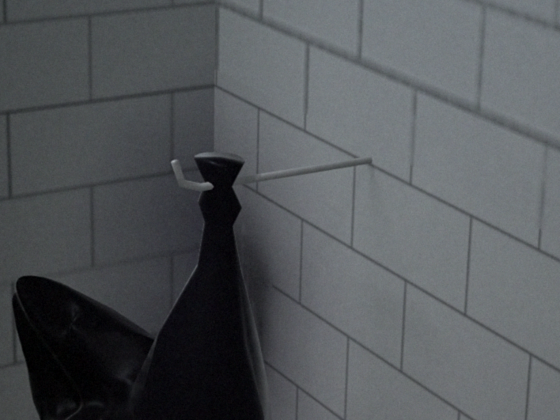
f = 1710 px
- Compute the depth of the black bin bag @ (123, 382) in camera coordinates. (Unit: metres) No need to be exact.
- 1.7 meters
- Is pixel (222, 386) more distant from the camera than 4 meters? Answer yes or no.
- no
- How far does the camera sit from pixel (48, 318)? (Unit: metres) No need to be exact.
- 1.8 meters
